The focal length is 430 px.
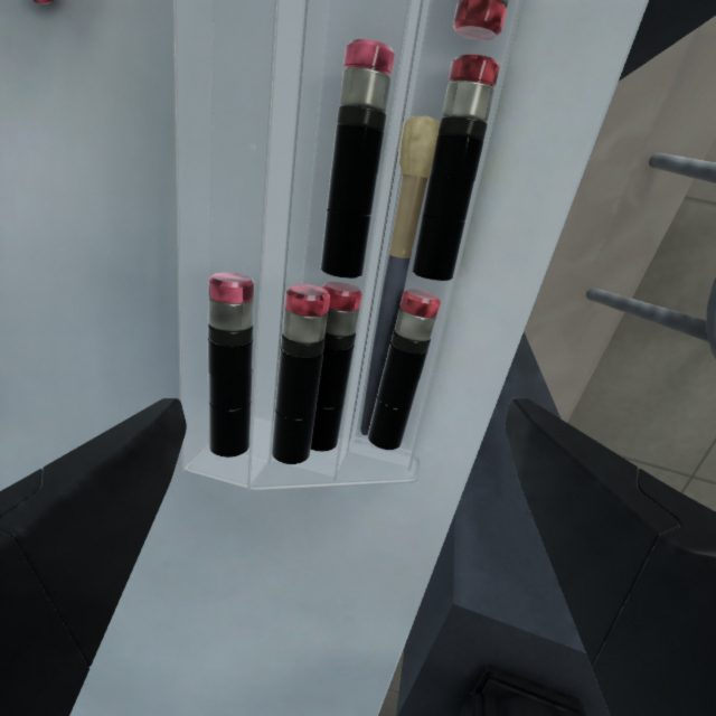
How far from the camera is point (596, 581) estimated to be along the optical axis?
79 mm

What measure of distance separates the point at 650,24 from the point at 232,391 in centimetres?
71.6

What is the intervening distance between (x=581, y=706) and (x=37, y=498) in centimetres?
34.7

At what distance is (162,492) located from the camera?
103 mm

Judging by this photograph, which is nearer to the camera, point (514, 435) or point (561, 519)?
point (561, 519)

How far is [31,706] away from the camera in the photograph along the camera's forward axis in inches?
2.73

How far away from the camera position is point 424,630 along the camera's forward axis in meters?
0.334

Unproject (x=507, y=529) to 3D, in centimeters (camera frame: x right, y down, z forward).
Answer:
(12.2, 14.1, 35.4)

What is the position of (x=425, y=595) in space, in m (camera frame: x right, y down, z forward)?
(0.058, 0.203, 0.370)

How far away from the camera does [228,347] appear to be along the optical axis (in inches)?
6.83

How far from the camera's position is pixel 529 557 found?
13.07 inches

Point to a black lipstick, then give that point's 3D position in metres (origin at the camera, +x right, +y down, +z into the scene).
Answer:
[344,244], at (-0.006, -0.045, 0.172)

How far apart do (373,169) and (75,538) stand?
14.6cm

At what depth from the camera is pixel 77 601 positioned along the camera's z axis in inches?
3.07

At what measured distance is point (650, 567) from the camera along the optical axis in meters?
0.066

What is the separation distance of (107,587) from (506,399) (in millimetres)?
556

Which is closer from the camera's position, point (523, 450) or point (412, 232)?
point (523, 450)

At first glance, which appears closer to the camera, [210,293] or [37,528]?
[37,528]
